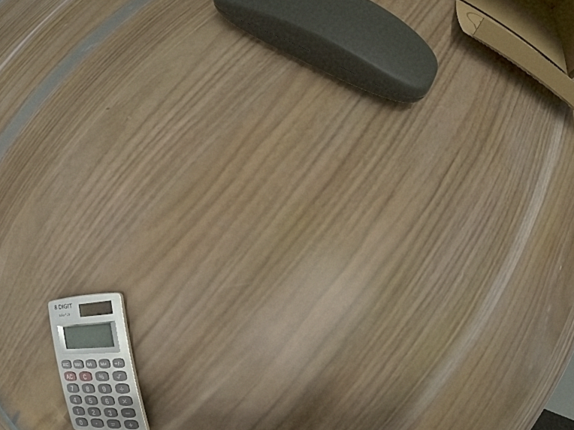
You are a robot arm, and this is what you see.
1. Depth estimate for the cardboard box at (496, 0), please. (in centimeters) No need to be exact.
23 cm
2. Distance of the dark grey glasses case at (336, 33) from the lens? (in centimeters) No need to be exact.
16 cm
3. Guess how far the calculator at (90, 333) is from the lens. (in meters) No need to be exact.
0.14 m
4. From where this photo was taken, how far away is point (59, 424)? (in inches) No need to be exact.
5 in
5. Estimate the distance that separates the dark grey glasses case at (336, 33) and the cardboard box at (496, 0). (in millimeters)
253 mm
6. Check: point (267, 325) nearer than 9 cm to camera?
no
